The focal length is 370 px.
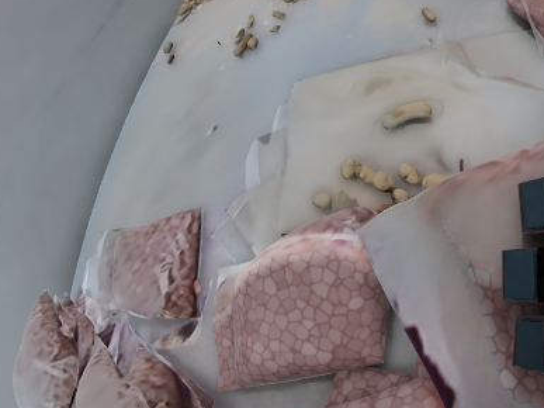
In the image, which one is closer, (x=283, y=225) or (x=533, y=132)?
(x=533, y=132)

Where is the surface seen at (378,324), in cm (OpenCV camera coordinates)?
(8.2, 9.3, 26.5)

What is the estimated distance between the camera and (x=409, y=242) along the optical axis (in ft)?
0.75

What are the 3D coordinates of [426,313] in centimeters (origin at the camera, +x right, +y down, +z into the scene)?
(9.8, 6.9, 21.2)

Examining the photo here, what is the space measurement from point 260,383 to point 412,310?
169 millimetres

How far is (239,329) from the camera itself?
1.062 feet

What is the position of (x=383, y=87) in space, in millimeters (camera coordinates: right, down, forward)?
(103, -114, 331)

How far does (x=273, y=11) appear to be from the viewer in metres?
0.47

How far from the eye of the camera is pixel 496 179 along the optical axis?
0.602 ft

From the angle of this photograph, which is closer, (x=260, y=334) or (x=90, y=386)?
(x=260, y=334)

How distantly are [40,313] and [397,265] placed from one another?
523 mm

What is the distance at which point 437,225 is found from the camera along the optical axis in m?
0.22

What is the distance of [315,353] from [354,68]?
276 millimetres

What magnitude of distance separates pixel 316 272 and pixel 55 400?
1.370 ft

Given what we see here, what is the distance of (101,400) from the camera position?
31.1cm

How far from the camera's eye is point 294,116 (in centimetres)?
38.0

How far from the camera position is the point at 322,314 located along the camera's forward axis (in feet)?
0.88

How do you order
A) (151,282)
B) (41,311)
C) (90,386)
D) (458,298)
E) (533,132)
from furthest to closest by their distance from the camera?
(41,311) > (151,282) > (90,386) > (533,132) > (458,298)

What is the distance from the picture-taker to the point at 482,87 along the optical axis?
27.5 cm

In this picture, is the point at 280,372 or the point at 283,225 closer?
the point at 280,372

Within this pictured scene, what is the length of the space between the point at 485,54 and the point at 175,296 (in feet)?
1.38

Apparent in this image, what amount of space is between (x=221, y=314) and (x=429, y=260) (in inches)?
9.20

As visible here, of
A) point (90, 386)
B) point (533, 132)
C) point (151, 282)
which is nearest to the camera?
point (533, 132)
